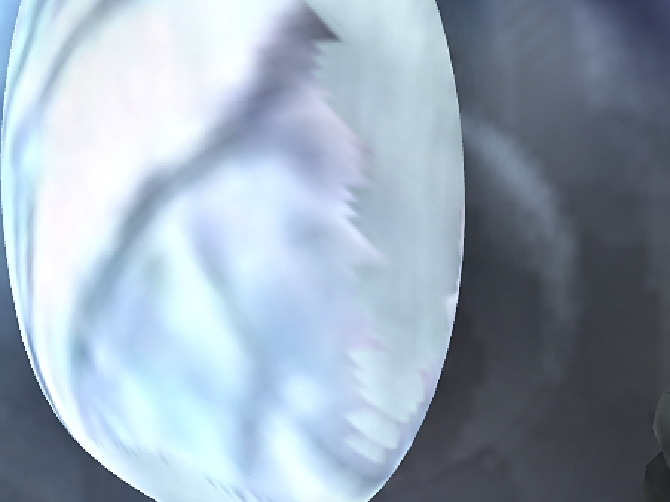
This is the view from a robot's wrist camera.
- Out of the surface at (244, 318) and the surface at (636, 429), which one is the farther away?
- The surface at (636, 429).
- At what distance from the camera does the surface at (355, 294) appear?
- Approx. 0.196 m.
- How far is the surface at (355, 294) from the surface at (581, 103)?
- Approx. 0.060 m.
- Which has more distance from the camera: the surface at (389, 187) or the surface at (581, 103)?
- The surface at (581, 103).
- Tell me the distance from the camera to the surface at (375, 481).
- Approx. 0.208 m.
